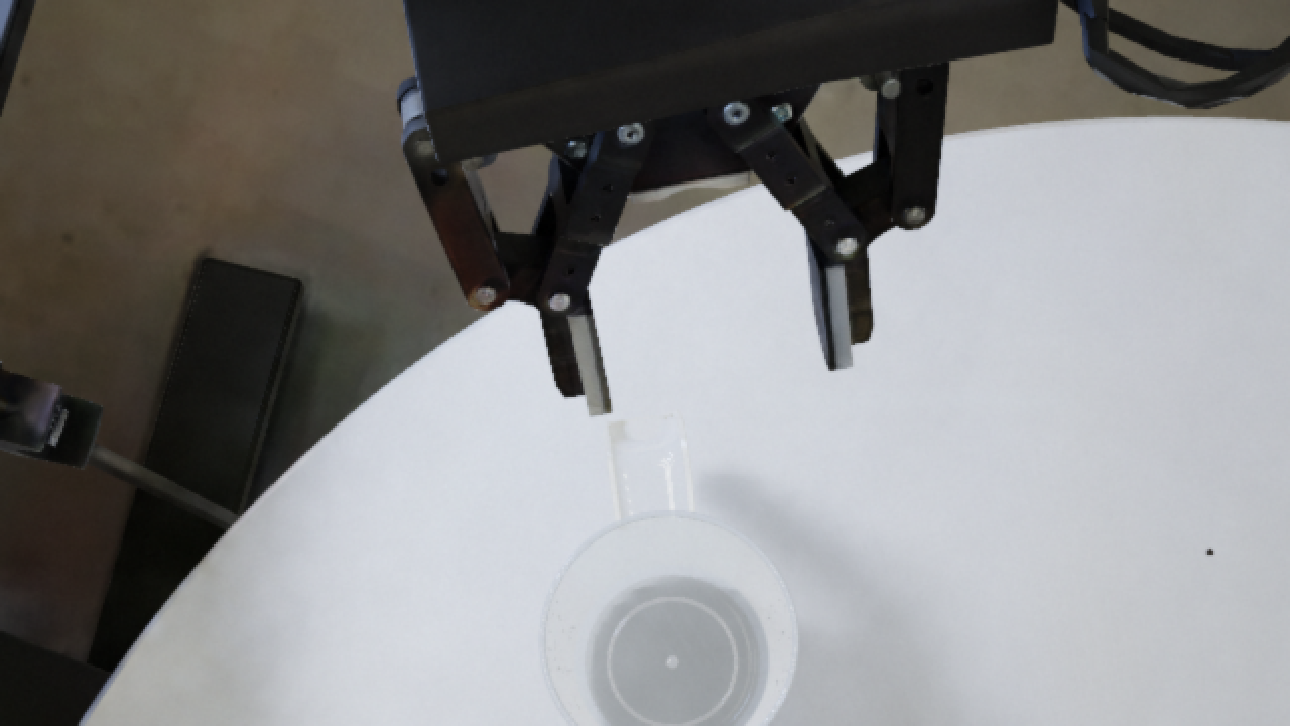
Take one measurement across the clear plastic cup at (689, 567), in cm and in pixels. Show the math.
Real size ≈ 7.0 cm
Endpoints: (560, 567), (778, 567)
Size in pixels = 778 - 560 = 218 px
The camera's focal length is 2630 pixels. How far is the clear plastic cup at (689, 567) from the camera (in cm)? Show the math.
Depth = focal length · real size / size in pixels = 2630 · 7.0 / 218 = 84.4 cm
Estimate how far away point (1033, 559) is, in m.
0.930
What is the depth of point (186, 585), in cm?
93.5
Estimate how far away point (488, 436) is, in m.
0.943
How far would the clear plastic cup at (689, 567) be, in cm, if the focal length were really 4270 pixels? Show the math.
Depth = focal length · real size / size in pixels = 4270 · 7.0 / 218 = 137.1 cm
